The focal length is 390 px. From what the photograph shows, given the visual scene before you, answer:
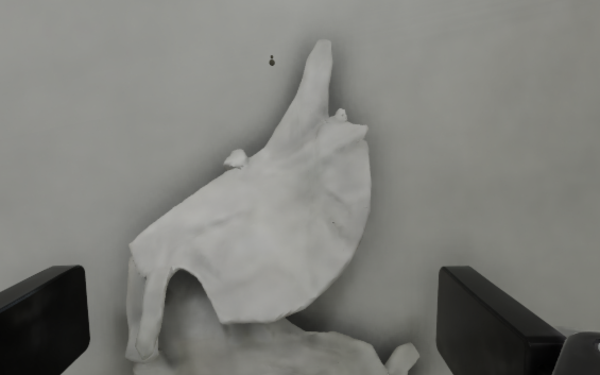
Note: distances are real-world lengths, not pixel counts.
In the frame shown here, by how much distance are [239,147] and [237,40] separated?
0.105 ft

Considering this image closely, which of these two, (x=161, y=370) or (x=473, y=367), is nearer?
(x=473, y=367)

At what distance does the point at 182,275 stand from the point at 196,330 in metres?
0.016

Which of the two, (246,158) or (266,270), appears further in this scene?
(246,158)

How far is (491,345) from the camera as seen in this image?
0.220 feet

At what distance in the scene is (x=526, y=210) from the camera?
0.123 metres

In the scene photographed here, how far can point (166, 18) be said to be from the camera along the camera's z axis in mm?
117

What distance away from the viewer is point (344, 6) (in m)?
0.117

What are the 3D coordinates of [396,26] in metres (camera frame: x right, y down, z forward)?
(0.029, -0.049, 0.117)

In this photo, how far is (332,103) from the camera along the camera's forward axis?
119 mm

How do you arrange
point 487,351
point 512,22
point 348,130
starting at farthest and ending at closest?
1. point 512,22
2. point 348,130
3. point 487,351

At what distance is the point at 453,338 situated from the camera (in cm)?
8.3

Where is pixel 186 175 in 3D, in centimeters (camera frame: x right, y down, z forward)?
(-3.6, -0.4, 12.1)

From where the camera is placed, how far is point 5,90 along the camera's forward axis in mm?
119

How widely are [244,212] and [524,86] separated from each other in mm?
94

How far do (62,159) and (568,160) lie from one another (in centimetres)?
15.9

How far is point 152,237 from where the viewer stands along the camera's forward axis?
99mm
